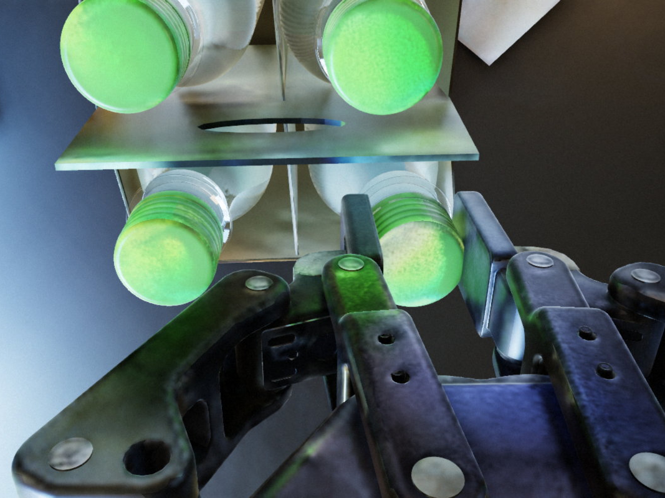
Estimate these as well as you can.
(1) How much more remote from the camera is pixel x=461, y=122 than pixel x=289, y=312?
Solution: 4.9 cm
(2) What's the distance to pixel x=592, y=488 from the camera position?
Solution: 7.8 cm
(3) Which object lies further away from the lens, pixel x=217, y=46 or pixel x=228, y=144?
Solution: pixel x=217, y=46
